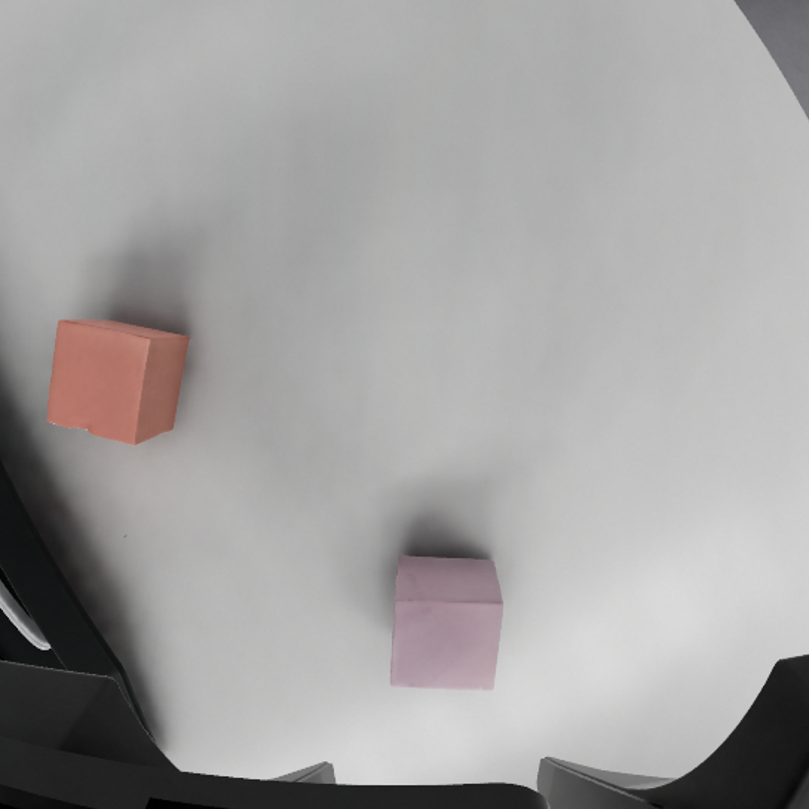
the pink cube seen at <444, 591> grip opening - 3.4 centimeters
